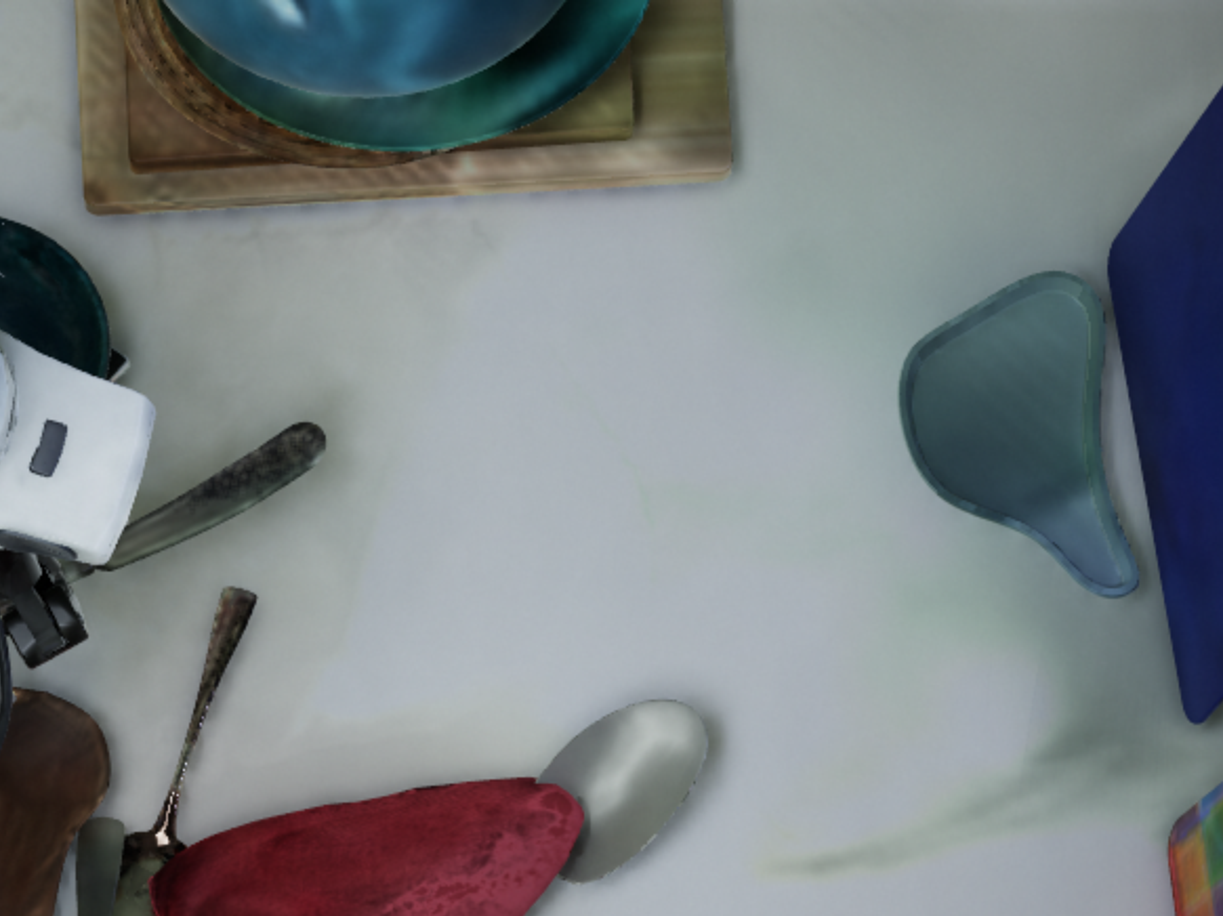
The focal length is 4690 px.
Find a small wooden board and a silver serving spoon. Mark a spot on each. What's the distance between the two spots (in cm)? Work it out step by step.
Small wooden board: at (192, 146), depth ≈ 203.0 cm
Silver serving spoon: at (648, 763), depth ≈ 192.0 cm
Difference in the image plane ≈ 32.4 cm
Depth difference = 203.0 - 192.0 = 11.0 cm
Distance = sqrt(difference in the image plane^2 + depth difference^2) = sqrt(32.4^2 + 11.0^2) = 34.2 cm
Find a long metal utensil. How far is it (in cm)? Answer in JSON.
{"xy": [152, 532], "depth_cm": 192.6}
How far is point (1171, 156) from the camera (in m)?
2.061
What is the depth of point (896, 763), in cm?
193.9
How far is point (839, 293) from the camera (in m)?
2.031
